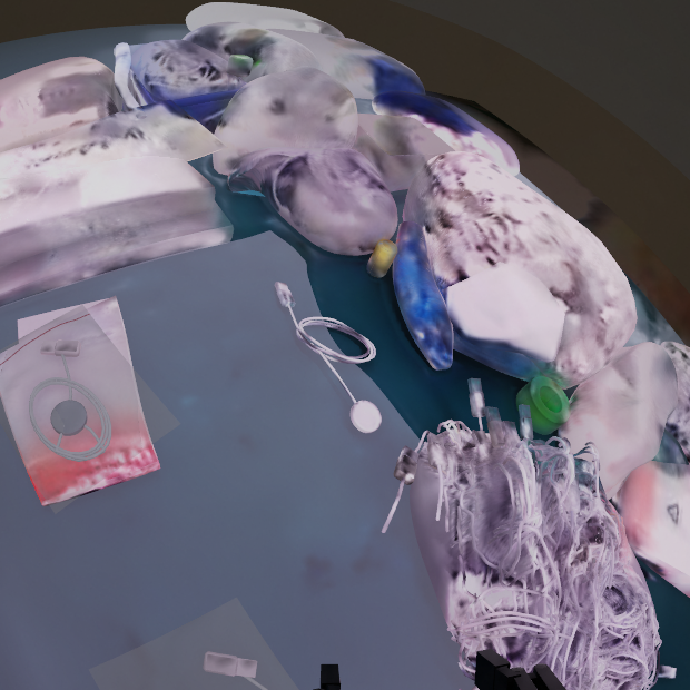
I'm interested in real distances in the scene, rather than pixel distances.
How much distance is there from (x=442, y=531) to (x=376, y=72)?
103.8cm

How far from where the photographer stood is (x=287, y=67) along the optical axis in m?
0.738

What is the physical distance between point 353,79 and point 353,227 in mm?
644

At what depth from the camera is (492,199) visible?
47.1cm

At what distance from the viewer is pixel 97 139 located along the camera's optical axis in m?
0.391

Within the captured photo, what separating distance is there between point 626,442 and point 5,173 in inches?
28.21

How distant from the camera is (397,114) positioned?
857 millimetres

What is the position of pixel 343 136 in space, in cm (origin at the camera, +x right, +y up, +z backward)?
(0.1, 31.7, -60.5)

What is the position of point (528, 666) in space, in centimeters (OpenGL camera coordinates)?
(13.2, -21.7, -22.1)

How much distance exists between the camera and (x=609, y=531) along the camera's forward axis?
28.9cm

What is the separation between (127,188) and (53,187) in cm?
8.1

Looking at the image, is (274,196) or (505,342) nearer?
(505,342)

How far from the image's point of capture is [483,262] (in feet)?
1.431

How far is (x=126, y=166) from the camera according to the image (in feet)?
1.311

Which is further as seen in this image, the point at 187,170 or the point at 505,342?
the point at 187,170

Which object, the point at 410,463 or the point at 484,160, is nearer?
the point at 410,463

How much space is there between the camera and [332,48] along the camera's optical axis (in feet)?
2.895
